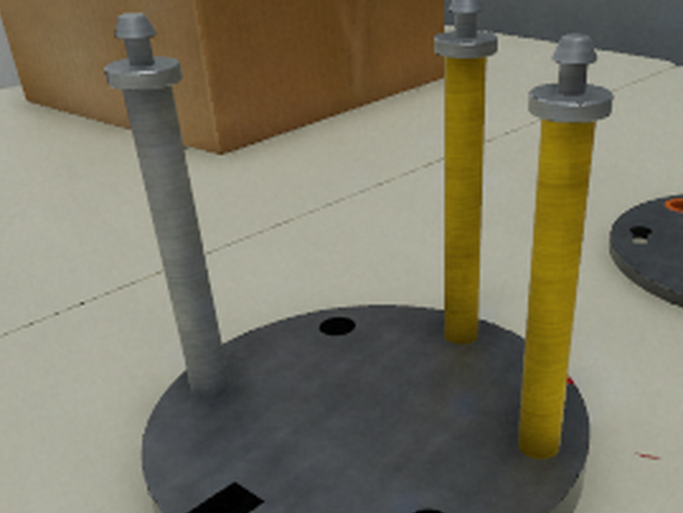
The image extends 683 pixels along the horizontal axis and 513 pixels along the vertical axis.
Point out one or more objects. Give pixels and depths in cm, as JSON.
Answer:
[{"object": "brown cardboard box", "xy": [272, 52], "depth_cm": 52.1}]

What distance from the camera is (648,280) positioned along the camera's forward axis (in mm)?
314

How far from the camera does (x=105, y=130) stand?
0.57 metres

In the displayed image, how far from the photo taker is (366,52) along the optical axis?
0.59 meters

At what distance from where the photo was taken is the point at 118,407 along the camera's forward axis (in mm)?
269

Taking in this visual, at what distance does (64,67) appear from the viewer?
0.59 m

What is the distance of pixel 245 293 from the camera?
1.114 ft

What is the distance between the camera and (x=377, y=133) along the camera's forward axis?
0.54 metres

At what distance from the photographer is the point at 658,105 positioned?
57.0cm
